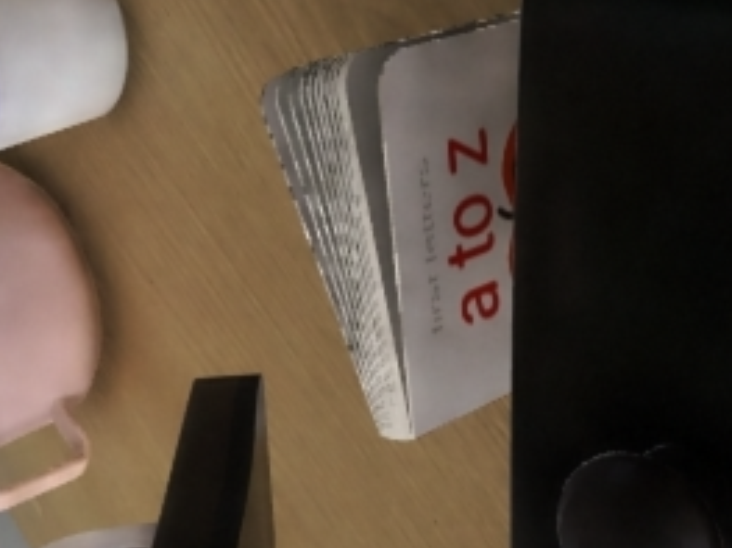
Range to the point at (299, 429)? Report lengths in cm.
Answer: Roughly 55.7 centimetres.
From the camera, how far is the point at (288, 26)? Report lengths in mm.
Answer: Roughly 499 millimetres.
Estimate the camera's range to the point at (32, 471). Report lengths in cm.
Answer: Roughly 72.5 centimetres.
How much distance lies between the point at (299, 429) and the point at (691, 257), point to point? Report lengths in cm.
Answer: Roughly 37.7 centimetres.
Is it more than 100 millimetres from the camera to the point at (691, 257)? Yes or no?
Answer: Yes.
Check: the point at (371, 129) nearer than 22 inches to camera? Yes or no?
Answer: Yes.
